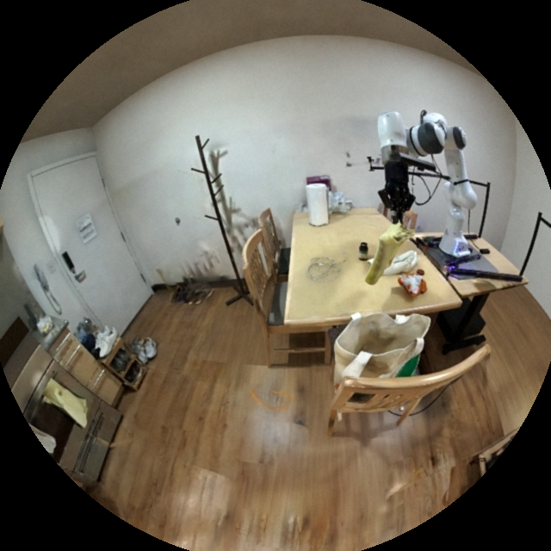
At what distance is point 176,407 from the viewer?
1.114 meters

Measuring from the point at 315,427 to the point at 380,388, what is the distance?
0.883m

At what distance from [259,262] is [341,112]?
1.420 metres

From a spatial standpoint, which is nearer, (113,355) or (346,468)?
(346,468)

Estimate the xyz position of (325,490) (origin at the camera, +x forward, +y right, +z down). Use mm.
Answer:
(577, 265, 1132)

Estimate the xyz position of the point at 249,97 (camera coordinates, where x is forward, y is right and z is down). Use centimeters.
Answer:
(117.3, -21.8, -147.5)

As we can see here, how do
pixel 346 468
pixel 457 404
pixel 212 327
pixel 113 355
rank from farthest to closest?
pixel 212 327, pixel 113 355, pixel 457 404, pixel 346 468

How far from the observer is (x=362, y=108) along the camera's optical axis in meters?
1.138

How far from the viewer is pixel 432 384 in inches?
11.75

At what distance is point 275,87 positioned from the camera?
3.637 feet

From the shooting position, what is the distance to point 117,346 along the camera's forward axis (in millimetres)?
1143

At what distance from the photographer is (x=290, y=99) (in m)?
1.168

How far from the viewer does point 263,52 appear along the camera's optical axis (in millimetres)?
891

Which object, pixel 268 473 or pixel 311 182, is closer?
pixel 268 473

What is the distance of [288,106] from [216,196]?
1051 mm

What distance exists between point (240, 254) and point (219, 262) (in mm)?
267

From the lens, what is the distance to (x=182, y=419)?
40.67 inches
